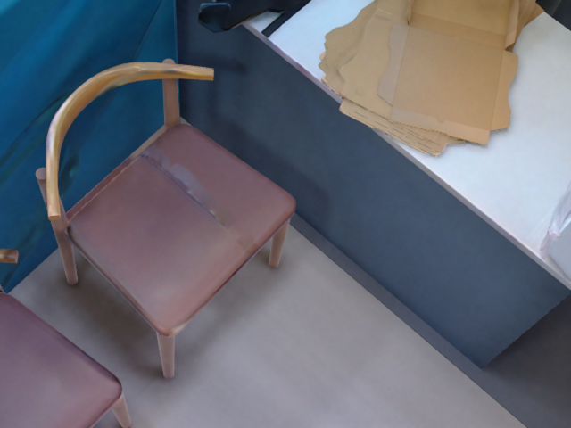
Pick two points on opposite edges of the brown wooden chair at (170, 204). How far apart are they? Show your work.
Physical span ≈ 60.0 cm
Endpoints: (65, 101), (239, 271)
Apparent span = √((239 − 65)² + (271 − 101)²) = 243 px
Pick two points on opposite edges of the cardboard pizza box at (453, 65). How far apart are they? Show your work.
Physical span ≈ 30.8 cm
Endpoints: (390, 56), (516, 74)
Apparent span = √((516 − 390)² + (74 − 56)²) = 127 px
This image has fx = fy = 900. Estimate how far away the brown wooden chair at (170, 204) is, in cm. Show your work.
Depth = focal length × physical span ÷ apparent span = 900 × 60.0 ÷ 243 = 222.2 cm
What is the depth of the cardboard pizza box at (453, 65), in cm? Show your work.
Depth = focal length × physical span ÷ apparent span = 900 × 30.8 ÷ 127 = 218.3 cm
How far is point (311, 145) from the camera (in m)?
2.495
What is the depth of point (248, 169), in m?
2.416
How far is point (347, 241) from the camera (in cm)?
277.7
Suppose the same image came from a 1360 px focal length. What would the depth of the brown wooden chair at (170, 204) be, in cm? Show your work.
Depth = focal length × physical span ÷ apparent span = 1360 × 60.0 ÷ 243 = 335.8 cm
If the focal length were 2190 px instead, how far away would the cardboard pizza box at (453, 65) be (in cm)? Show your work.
Depth = focal length × physical span ÷ apparent span = 2190 × 30.8 ÷ 127 = 531.1 cm
